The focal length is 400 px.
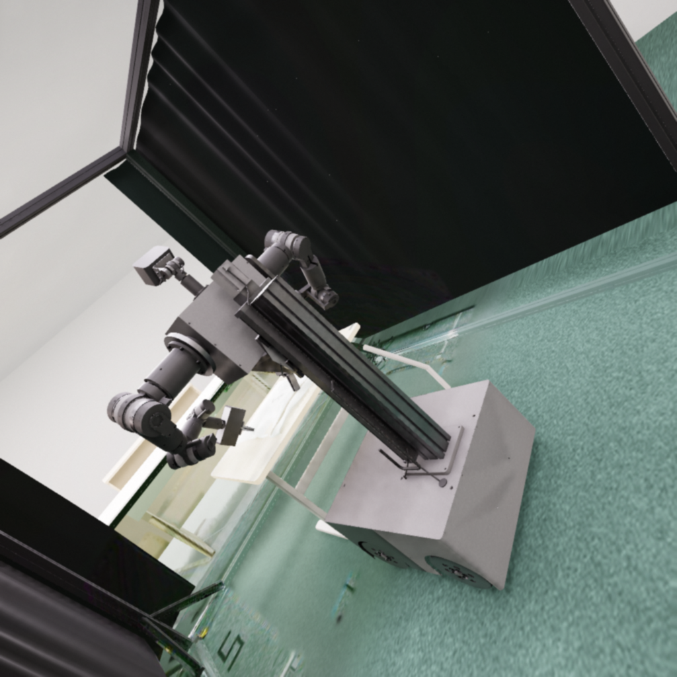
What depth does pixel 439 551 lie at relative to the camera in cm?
109.4

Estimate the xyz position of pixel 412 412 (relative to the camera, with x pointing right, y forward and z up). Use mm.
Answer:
(217, 1176, -219)

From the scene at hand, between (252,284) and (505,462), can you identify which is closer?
(252,284)

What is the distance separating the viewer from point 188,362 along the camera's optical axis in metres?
1.097

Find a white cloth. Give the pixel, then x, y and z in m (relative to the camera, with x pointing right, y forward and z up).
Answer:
(287,397), at (-0.217, 1.686, -0.250)

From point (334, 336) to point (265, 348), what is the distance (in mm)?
195

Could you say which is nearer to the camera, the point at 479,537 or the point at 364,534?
the point at 479,537

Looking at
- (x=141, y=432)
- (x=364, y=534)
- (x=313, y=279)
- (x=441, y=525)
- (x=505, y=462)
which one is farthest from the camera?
(x=313, y=279)

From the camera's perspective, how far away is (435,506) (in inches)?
43.68

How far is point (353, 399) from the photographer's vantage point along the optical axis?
3.804ft

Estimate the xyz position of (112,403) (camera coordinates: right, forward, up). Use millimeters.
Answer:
(-583, 1028, -168)

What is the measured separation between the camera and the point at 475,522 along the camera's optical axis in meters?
1.100

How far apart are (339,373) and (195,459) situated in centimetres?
54.5

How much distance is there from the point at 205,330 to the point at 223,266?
188 mm

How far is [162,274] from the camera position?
1.176 metres

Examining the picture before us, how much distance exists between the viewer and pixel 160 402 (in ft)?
3.380

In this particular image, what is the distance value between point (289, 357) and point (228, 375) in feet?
0.760

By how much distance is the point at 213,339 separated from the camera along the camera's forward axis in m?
1.111
